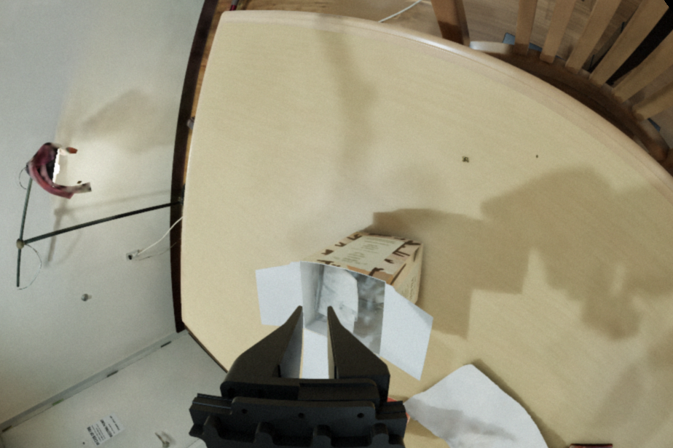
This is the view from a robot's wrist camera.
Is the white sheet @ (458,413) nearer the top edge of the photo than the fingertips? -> no
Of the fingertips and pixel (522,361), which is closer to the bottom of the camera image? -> pixel (522,361)
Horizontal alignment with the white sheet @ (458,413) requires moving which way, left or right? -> right
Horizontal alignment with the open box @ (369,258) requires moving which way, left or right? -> right
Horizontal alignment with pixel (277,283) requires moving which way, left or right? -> left
